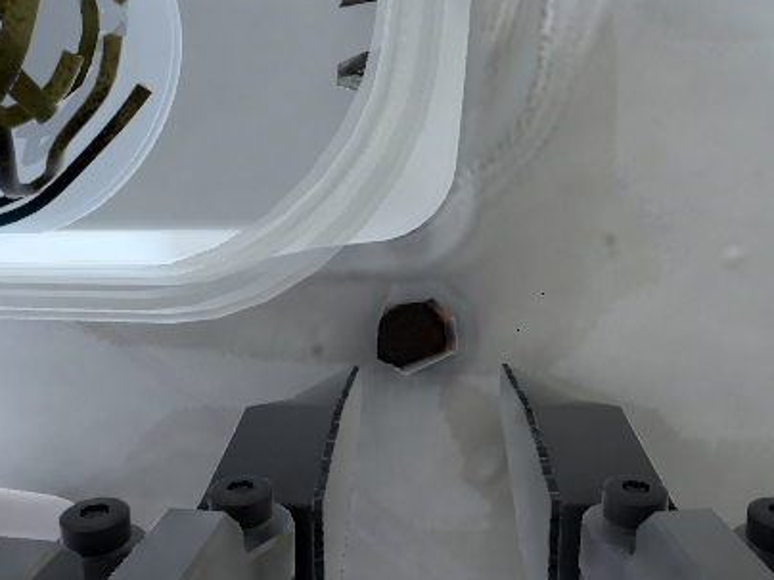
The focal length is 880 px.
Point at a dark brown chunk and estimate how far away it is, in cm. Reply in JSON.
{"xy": [432, 326], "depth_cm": 17.1}
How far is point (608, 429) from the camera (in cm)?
11.0
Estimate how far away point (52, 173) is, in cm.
16.8
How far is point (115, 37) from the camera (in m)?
0.156
